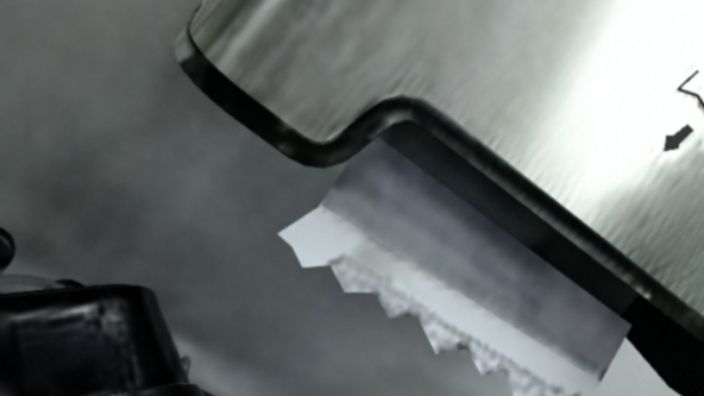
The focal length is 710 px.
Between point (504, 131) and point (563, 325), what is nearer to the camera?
point (504, 131)

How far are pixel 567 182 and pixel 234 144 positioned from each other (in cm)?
24.8

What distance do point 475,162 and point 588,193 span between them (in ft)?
0.16

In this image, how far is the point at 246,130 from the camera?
1.488ft

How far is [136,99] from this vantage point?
43.9 cm

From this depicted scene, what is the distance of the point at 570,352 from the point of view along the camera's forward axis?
0.36 m

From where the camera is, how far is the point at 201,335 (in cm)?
50.3

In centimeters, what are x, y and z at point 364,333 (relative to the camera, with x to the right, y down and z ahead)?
(1.0, 9.7, 51.9)

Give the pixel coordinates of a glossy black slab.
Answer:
[0, 384]

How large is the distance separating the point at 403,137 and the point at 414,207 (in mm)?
33

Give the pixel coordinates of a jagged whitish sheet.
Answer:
(469, 282)

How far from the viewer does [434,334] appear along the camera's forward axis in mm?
347

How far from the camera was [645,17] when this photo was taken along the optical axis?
244mm

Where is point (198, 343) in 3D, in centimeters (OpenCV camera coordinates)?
(-10.3, 9.8, 50.5)

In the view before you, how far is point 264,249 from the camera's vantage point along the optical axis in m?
0.48

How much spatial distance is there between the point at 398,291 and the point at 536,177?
10.5 cm

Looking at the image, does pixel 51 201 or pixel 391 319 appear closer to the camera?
pixel 51 201

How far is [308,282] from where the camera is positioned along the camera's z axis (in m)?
0.50
